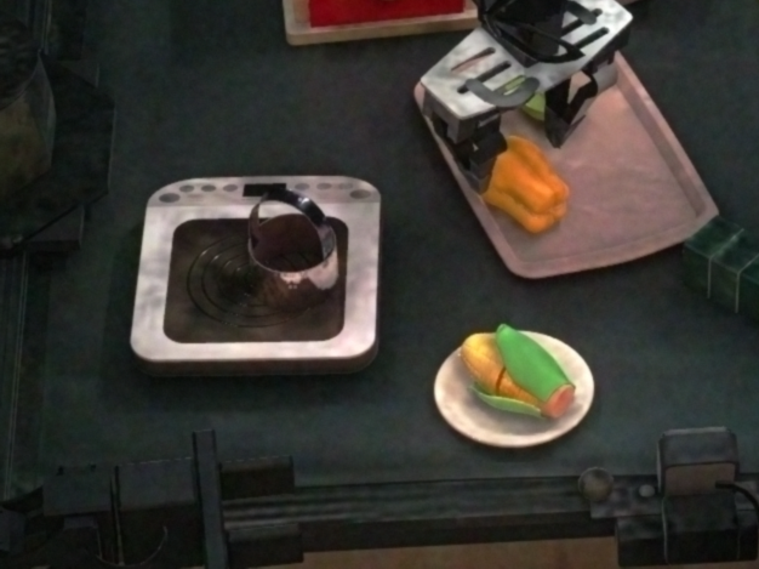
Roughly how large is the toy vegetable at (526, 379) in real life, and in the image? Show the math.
Physical size ≈ 7.7 cm
Edge pixels: (461, 345), (569, 402)
Size in the image = √((569 - 461)² + (402 - 345)²) = 122 px
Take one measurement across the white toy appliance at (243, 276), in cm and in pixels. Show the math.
Physical size ≈ 15.5 cm
Edge pixels: (138, 276), (380, 276)
Size in the image = 380 - 138 = 242 px
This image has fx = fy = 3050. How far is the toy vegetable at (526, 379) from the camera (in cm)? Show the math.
Distance from the camera = focal length · physical size / size in the image = 3050 · 7.7 / 122 = 192.5 cm
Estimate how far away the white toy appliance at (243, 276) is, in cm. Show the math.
Distance from the camera = focal length · physical size / size in the image = 3050 · 15.5 / 242 = 195.4 cm
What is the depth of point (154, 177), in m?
2.07
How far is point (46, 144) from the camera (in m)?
2.02
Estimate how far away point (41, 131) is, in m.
2.01
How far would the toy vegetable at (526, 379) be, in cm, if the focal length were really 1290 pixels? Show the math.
Distance from the camera = focal length · physical size / size in the image = 1290 · 7.7 / 122 = 81.4 cm
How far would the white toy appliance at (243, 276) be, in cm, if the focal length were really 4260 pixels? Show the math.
Distance from the camera = focal length · physical size / size in the image = 4260 · 15.5 / 242 = 272.9 cm
